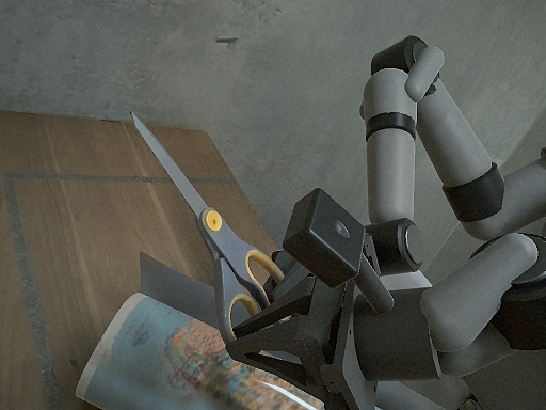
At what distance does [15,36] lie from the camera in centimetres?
102.8

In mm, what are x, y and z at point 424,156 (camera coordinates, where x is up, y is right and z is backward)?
(168, 525, -1834)

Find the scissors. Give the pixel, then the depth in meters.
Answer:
[225,267], 0.391 meters

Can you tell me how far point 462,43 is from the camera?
61.17 inches

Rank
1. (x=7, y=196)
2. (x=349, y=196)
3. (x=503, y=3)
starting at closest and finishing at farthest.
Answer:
(x=7, y=196), (x=503, y=3), (x=349, y=196)

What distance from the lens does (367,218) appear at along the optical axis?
193.0cm

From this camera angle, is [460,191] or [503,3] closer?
[460,191]

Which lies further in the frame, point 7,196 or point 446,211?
point 446,211

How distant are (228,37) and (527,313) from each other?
3.448ft

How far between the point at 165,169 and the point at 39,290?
1.714ft

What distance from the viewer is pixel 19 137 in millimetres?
1061

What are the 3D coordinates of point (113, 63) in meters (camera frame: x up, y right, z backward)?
(0.305, -0.344, -1.146)

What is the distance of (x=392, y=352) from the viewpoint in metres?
0.314

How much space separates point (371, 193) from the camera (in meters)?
0.648

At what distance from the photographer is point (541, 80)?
1.833 m

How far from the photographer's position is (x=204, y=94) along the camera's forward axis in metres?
1.294

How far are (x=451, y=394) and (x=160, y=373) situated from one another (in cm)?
66.2

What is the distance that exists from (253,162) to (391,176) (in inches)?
35.39
